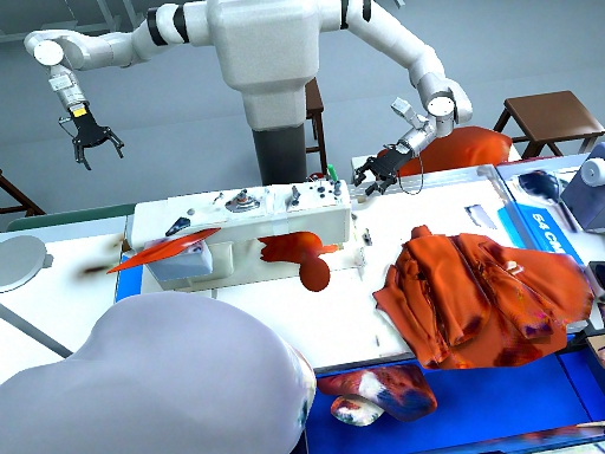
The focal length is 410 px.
What does the orange fabric at (470, 312) measure across? 0.115 m
Width across the small whitish cloth at (355, 414), please. 0.062 m
I need to know which is nearer the camera, the white sewing machine at (214, 263) or the small whitish cloth at (355, 414). The small whitish cloth
I'd like the real length of the small whitish cloth at (355, 414), please. 0.088 m
